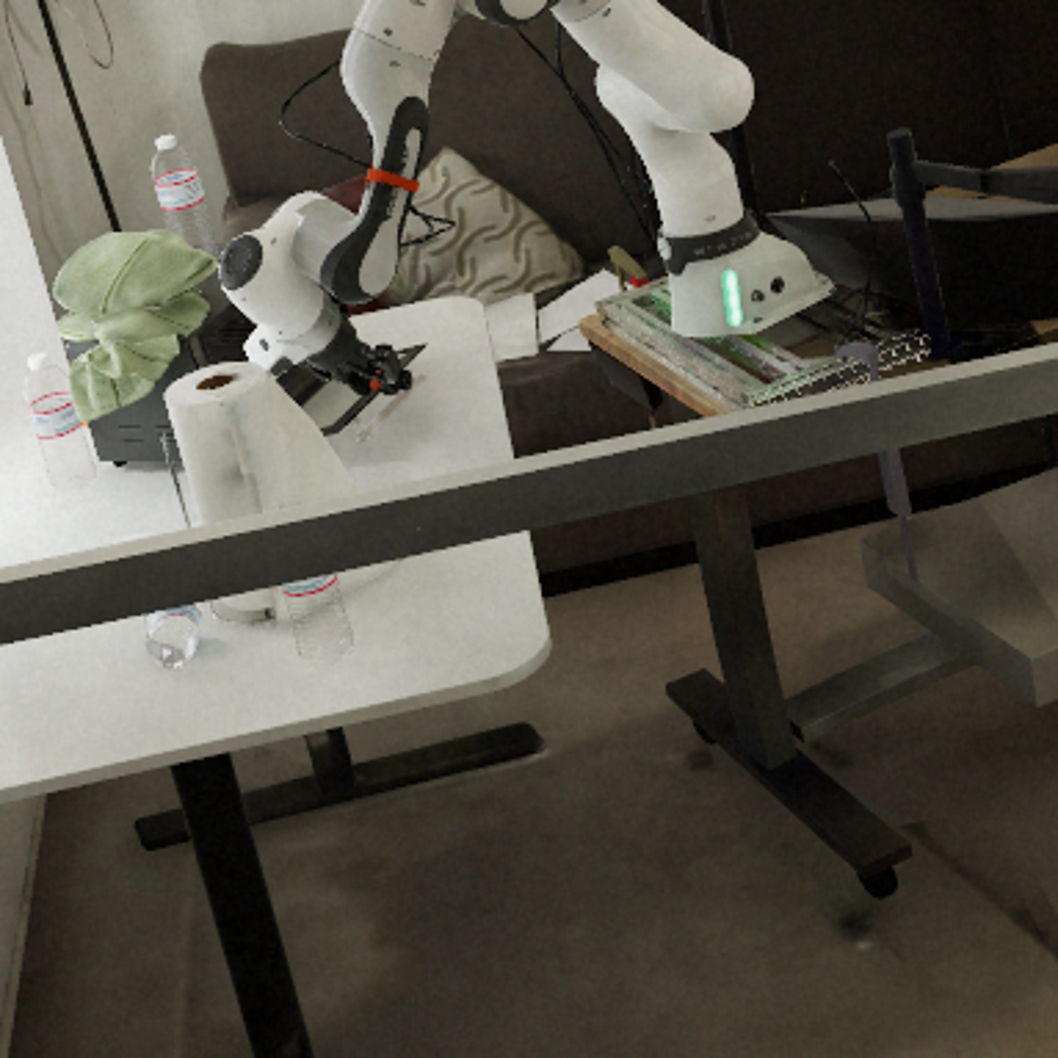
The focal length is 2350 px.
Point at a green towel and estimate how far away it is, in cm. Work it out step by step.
Position in the image: (136, 291)
Edges: (69, 379), (177, 235)
Apparent size = sqrt((177 - 69)^2 + (379 - 235)^2) = 180 px
Actual size ≈ 24.4 cm
Depth = focal length * actual size / apparent size = 2350 * 24.4 / 180 = 318.6 cm
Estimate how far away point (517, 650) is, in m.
2.620
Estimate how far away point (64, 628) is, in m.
1.994
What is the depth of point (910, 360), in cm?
308.4
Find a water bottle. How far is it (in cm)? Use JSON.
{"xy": [313, 617], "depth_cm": 263.4}
